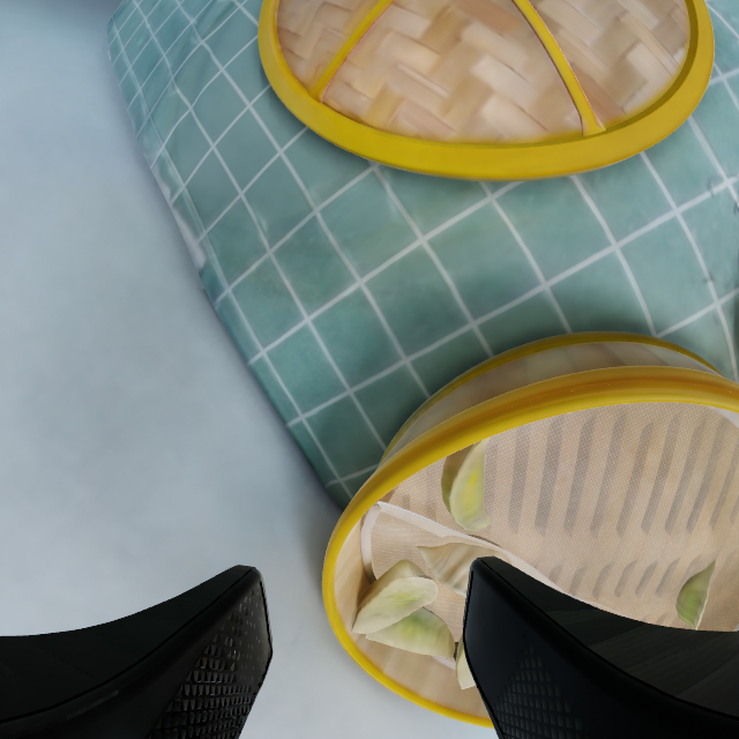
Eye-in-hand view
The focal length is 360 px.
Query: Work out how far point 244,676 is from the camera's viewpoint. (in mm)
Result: About 46 mm
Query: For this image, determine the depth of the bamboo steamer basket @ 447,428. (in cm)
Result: About 11.0 cm
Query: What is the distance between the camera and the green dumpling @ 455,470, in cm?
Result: About 14.2 cm
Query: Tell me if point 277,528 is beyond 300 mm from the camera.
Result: No
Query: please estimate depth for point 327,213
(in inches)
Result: About 6.9 in
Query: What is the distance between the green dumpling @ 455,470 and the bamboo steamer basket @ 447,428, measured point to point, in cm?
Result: About 4.1 cm
